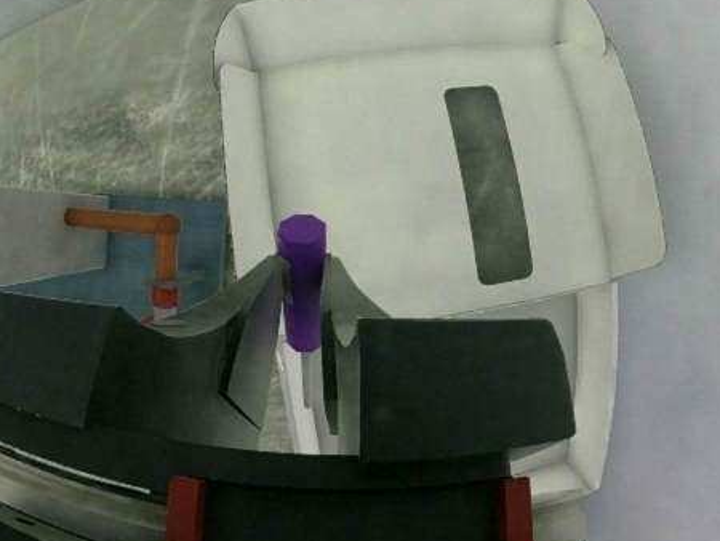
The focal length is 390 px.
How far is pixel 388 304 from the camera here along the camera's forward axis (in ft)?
0.907

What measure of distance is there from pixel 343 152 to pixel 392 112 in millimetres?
49

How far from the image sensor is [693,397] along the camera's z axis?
233mm

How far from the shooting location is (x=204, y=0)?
29.6 cm

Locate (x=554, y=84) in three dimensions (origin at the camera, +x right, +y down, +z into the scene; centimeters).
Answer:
(16.7, -15.0, 27.6)

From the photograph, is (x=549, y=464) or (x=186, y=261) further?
(x=549, y=464)

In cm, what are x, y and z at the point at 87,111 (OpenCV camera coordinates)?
(-27.6, -15.8, 30.5)

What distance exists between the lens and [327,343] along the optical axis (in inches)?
3.26

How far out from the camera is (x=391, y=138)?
0.903 feet

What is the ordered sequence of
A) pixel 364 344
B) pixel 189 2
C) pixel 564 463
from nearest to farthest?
pixel 364 344
pixel 189 2
pixel 564 463

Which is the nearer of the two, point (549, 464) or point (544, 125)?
point (544, 125)

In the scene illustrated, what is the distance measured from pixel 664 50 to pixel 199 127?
40.3 cm

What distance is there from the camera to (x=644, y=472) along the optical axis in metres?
0.289

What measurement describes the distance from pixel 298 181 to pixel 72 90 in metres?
0.285

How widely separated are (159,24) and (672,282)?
53.0 centimetres

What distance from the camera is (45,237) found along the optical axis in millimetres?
223

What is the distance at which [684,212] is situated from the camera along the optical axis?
23.6 centimetres

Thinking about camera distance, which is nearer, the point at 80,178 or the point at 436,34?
the point at 436,34

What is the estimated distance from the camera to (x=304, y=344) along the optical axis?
167 millimetres

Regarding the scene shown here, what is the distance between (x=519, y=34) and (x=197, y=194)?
31.3 cm

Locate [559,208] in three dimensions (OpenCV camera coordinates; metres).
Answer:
(0.156, -0.044, 0.277)

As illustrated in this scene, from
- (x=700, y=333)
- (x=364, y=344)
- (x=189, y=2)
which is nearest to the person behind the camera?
(x=364, y=344)

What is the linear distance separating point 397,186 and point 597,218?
168mm
